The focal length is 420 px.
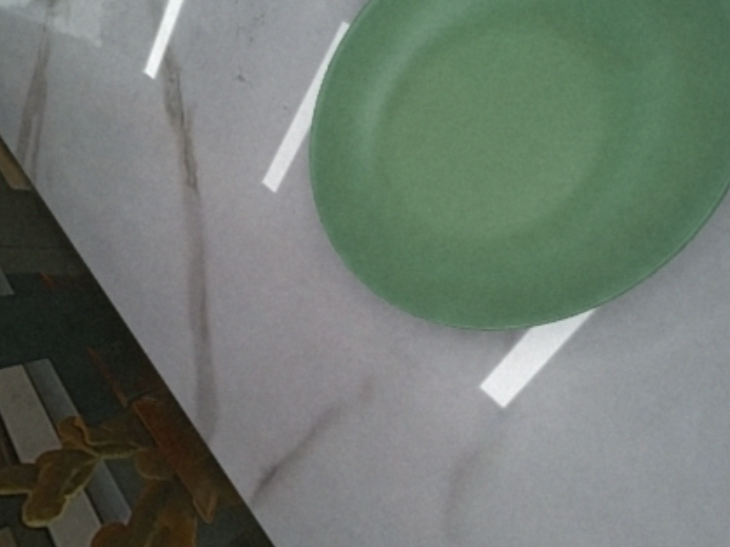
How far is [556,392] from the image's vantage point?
0.20m

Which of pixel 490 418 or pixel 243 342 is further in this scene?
pixel 243 342

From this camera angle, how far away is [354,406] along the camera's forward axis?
0.25 meters

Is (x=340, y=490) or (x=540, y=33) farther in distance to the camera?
(x=340, y=490)

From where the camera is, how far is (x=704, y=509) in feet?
0.57

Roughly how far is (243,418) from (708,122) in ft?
0.96

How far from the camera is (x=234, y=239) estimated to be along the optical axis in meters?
0.30

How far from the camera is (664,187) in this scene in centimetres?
16.3

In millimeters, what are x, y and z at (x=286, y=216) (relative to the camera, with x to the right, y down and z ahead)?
(-53, -38, 271)

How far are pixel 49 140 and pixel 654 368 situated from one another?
586 mm

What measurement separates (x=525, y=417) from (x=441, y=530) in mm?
77

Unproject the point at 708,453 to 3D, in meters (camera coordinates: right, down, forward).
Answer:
(0.124, 0.066, 0.173)

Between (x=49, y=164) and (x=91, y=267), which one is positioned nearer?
(x=91, y=267)

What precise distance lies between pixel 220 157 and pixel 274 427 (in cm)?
19.7

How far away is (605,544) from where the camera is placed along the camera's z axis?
0.19 meters

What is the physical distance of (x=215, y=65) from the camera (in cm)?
30.2

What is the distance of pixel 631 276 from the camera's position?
0.16 metres
